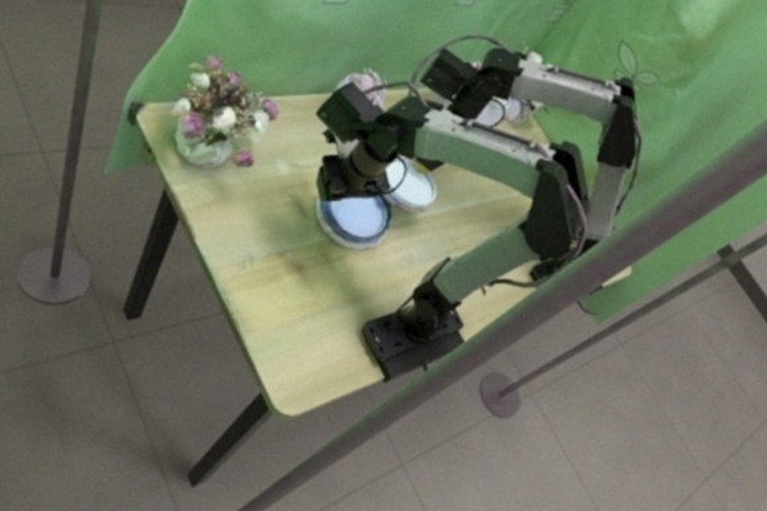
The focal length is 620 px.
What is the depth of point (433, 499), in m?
1.786
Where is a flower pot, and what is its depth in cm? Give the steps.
Pixel: (199, 140)
Endpoints: (197, 164), (241, 74)
Size in the image = sqrt((241 - 197)**2 + (164 - 74)**2) = 100 px
Physical size ~ 17.0 cm
Distance = focal length * physical size / size in the image = 620 * 17.0 / 100 = 105.4 cm
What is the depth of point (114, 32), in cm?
206.9
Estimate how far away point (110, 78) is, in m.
1.966
